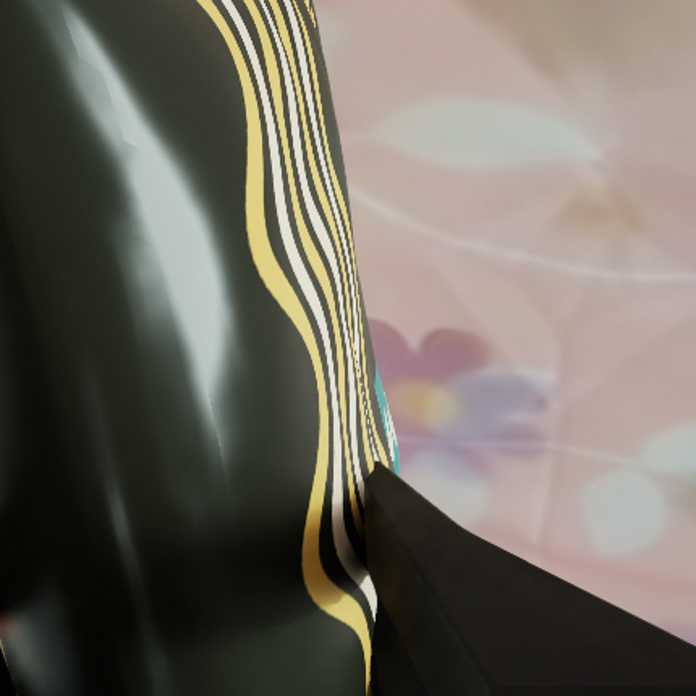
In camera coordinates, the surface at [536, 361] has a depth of 0.481 metres.
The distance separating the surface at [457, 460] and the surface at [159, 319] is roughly 0.431 metres.
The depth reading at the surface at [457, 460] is 0.539 metres.
